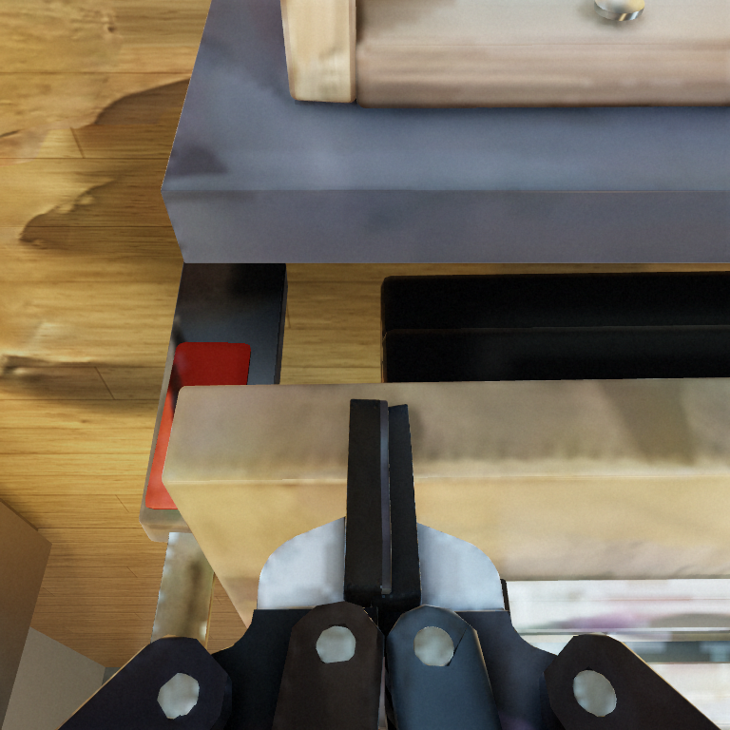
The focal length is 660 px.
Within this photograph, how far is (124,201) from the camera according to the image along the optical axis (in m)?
1.045

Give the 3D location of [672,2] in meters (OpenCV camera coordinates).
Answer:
(0.059, -0.070, 0.127)

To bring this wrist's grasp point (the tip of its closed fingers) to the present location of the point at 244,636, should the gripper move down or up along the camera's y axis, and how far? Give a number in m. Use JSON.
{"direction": "down", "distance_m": 0.023}

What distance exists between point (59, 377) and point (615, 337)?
1483 mm

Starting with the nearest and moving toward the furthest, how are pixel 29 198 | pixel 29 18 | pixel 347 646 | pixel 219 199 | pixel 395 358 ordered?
pixel 347 646, pixel 219 199, pixel 395 358, pixel 29 18, pixel 29 198

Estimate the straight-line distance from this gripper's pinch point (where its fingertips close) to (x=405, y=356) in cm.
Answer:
5.2

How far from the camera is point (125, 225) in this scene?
1.087m

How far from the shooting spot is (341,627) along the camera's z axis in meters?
0.083

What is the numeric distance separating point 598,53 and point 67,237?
113.7cm

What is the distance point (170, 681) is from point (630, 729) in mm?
53

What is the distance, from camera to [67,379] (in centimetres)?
146.6

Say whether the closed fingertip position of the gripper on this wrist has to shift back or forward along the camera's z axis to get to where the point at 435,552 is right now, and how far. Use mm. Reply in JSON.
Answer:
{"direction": "back", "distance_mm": 25}

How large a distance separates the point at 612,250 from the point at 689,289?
74 mm

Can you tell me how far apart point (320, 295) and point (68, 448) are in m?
0.926

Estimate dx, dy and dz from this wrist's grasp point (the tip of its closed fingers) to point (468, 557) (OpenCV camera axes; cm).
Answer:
(1.3, 1.5, -2.5)

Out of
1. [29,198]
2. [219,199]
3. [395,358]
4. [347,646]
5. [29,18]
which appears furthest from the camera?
[29,198]

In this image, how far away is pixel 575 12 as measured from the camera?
0.125 meters

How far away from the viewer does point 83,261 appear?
1.157m

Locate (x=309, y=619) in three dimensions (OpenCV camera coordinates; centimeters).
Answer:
(-0.7, 3.2, 8.4)

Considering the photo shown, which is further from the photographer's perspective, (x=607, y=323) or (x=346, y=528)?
(x=607, y=323)

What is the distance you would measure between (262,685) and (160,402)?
0.192 meters

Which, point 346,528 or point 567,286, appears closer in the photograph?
point 346,528

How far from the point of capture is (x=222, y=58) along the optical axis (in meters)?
0.140

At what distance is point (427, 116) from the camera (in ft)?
0.422

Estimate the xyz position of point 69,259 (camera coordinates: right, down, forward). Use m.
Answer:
(-0.515, -0.183, 1.153)

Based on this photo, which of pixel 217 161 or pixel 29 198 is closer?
pixel 217 161

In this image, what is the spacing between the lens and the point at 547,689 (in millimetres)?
78
